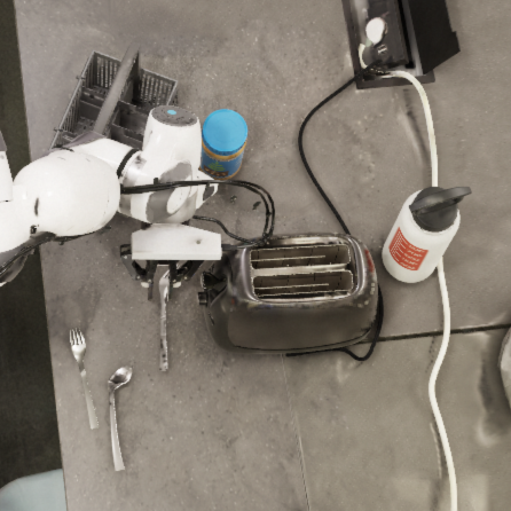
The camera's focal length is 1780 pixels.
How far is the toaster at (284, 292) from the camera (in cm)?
281.7
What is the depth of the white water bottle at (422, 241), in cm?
277.9
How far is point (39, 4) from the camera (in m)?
3.02
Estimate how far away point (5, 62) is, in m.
4.03
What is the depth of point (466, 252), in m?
2.93
